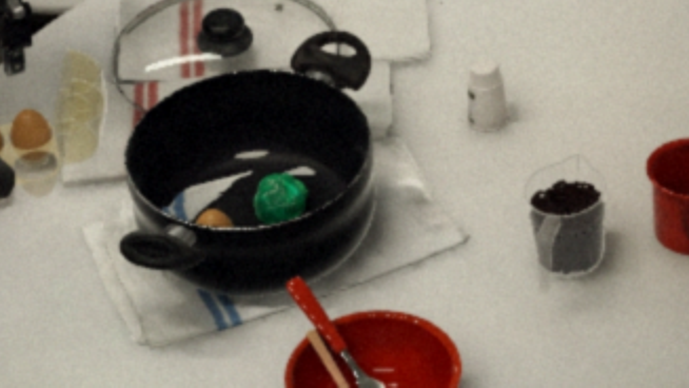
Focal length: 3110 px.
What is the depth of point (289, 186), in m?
3.052
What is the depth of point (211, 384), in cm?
291.1
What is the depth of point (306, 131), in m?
3.139
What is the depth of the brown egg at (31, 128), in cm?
318.8
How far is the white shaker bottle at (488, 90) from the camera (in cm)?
327.6
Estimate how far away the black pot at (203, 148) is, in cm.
316.1
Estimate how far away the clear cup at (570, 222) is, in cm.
300.4
